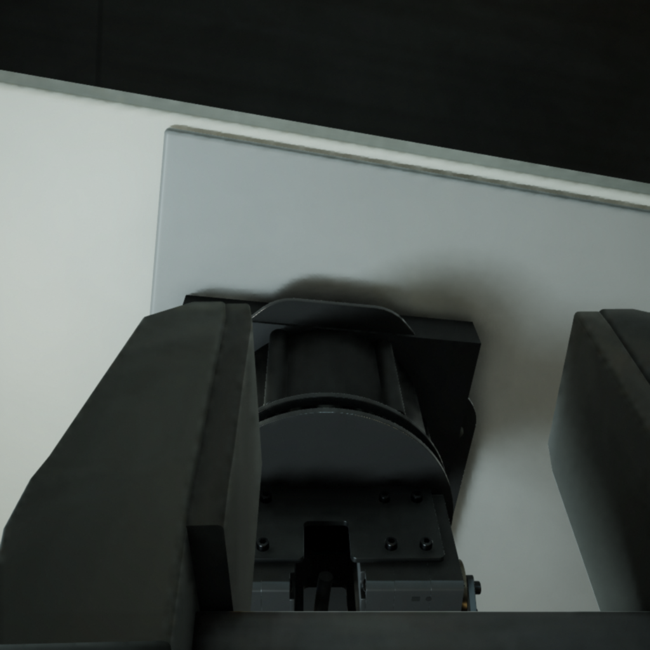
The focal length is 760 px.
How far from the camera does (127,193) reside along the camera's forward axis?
33.5 cm

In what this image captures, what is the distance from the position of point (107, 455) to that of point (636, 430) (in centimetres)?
4.8

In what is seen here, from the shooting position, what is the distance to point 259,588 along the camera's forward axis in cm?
25.0

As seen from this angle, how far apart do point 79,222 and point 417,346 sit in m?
0.16

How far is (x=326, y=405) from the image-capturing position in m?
0.28

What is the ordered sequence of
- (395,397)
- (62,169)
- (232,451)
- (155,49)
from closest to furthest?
(232,451) → (395,397) → (62,169) → (155,49)

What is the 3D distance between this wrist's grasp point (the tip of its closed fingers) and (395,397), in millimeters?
206

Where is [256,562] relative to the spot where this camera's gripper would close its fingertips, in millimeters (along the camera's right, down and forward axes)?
(-33, 73, 163)

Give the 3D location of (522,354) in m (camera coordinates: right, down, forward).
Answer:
(0.096, 0.014, 0.370)

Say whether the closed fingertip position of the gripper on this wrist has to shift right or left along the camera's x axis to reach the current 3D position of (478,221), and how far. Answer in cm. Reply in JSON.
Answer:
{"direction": "right", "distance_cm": 5.8}

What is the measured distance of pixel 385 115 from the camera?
2.456ft

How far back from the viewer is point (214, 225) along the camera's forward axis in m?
0.34

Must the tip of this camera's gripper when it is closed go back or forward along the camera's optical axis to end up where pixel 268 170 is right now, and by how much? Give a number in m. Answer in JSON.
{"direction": "forward", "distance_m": 0.231}

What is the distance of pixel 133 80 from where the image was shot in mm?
729

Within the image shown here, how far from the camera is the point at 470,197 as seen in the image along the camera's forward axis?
0.33 meters

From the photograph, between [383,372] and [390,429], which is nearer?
[390,429]

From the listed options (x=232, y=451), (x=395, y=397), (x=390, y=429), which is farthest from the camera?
(x=395, y=397)

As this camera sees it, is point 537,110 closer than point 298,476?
No

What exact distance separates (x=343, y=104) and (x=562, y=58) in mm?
212

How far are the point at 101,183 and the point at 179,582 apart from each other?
30.3 centimetres

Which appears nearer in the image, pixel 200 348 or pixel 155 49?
pixel 200 348

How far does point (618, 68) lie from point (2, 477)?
647 mm

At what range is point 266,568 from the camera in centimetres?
25.6

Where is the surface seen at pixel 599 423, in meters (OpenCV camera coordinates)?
(0.029, 0.010, 0.080)

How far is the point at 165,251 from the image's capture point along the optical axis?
34.1cm

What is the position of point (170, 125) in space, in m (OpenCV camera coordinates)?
(-0.065, -0.084, 0.322)

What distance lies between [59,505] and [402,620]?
0.093 ft
